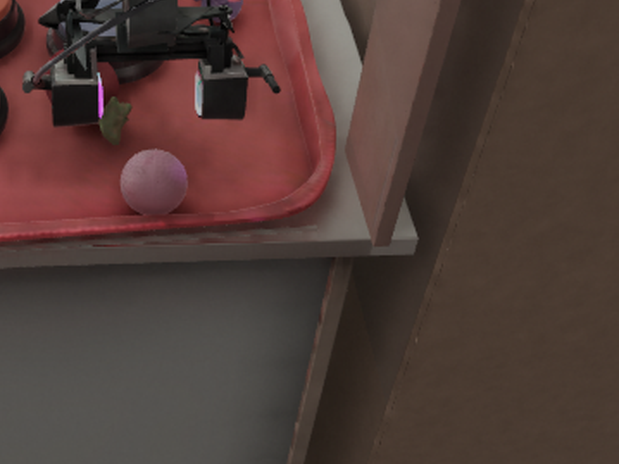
<question>Please estimate how far the pink ball at (x=161, y=190) lies from the spot at pixel (x=57, y=345).</question>
<answer>~17.9cm</answer>
<question>What depth would a depth sensor at the camera report for the pink ball at (x=161, y=190)?</question>
<answer>Looks like 62.2cm.</answer>
<question>Estimate the camera's range to the spot at pixel (x=57, y=345).</question>
<answer>Looks like 73.5cm.</answer>
<question>In this picture, how far from the camera is the spot at pixel (x=28, y=218)?</question>
<answer>Estimated at 63.7cm.</answer>
